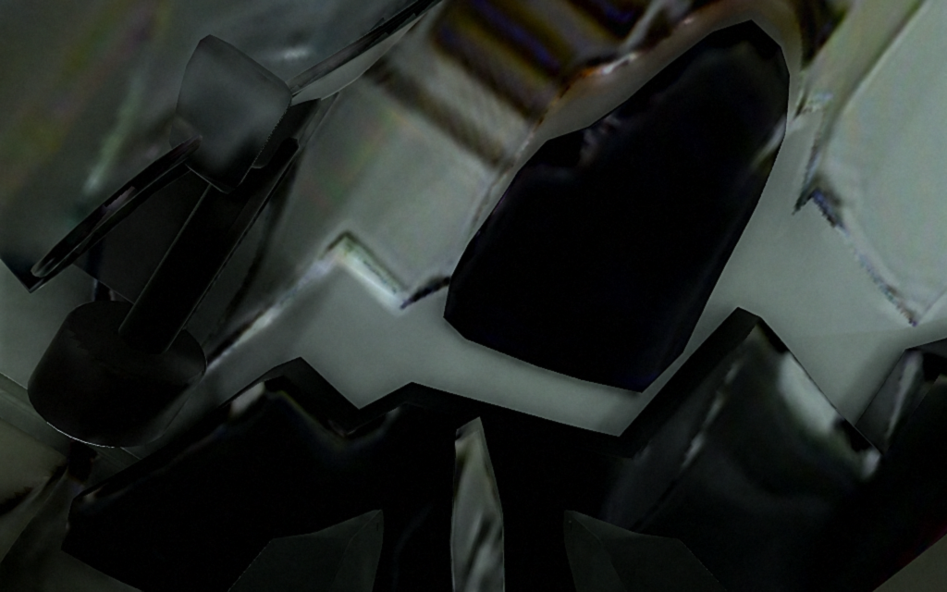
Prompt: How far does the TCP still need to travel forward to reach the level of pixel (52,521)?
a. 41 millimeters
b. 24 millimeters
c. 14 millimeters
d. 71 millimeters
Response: b

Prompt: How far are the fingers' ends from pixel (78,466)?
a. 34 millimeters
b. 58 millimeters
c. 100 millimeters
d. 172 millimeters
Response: c

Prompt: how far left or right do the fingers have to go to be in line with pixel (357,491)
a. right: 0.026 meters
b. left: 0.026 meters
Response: b

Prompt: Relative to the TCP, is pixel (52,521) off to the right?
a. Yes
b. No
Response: b

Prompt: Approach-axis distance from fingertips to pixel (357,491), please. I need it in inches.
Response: 0.2 inches

